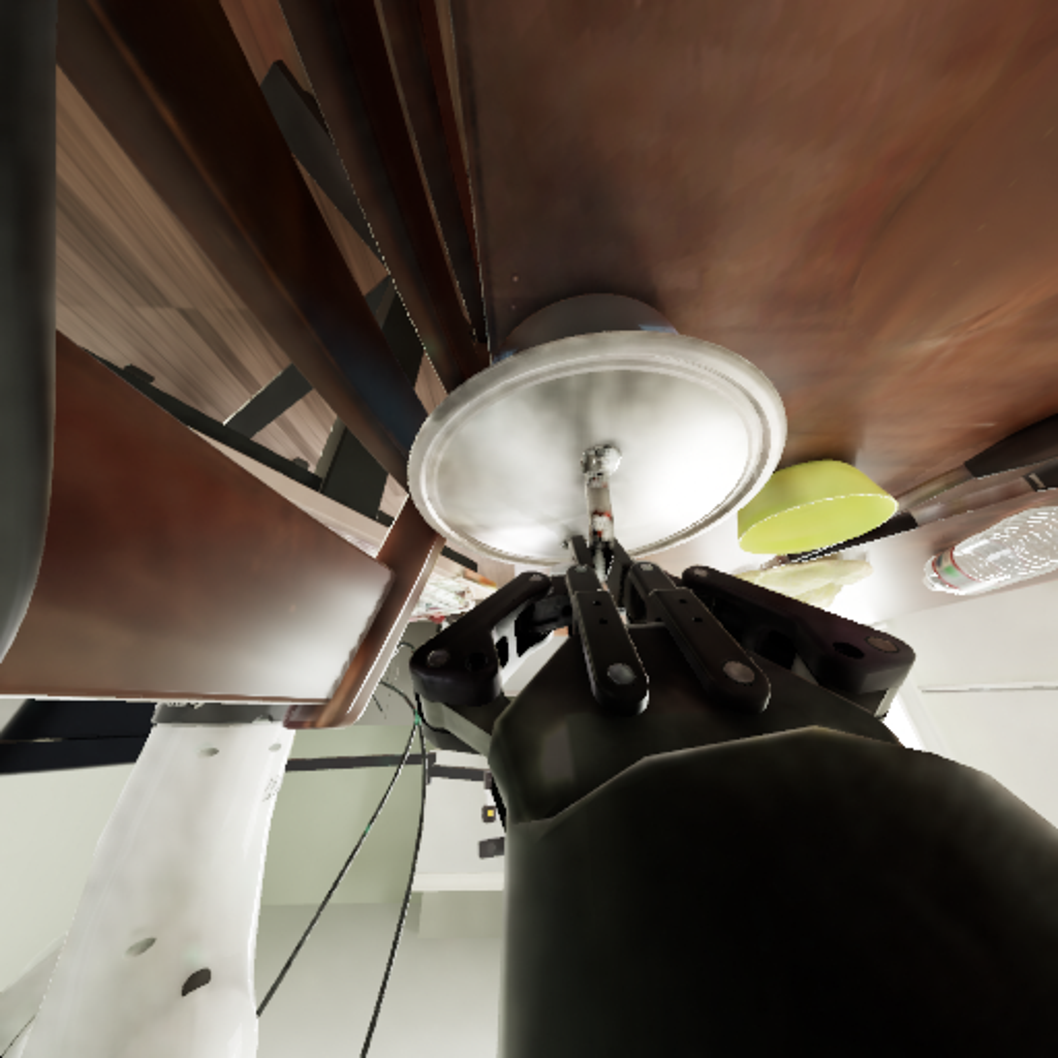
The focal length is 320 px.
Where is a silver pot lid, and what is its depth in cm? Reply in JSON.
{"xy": [703, 414], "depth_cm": 13.0}
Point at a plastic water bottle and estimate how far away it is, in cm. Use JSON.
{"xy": [1034, 552], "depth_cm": 34.6}
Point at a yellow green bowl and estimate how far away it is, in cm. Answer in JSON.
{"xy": [804, 490], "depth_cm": 27.1}
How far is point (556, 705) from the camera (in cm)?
7.0
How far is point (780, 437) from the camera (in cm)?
13.9
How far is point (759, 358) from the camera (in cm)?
20.4
